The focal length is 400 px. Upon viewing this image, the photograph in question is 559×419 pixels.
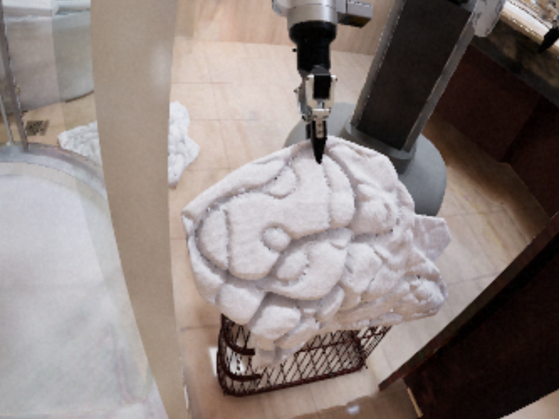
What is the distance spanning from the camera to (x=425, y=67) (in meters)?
0.916

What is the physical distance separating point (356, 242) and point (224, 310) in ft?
0.719

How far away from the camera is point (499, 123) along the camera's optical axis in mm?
1413

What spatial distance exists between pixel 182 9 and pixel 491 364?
2.117 metres

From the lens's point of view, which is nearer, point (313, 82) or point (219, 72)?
point (313, 82)

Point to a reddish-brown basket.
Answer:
[240, 351]

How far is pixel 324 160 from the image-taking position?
1.812 feet

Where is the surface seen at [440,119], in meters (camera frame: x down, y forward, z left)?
(-0.507, 2.053, -0.888)

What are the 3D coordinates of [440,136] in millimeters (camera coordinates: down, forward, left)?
(-385, 1925, -830)

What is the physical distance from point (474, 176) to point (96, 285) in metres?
1.654

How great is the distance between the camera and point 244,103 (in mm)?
1757

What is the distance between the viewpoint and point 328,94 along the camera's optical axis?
1.711 feet

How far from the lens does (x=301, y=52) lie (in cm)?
53.0

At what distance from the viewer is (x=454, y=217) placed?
151.3 centimetres

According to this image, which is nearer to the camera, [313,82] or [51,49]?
[313,82]

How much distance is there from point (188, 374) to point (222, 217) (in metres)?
0.592

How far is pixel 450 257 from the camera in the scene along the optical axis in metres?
1.357

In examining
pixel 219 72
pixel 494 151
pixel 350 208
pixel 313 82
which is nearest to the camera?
pixel 313 82

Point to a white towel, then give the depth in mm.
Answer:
[318,268], 547 mm
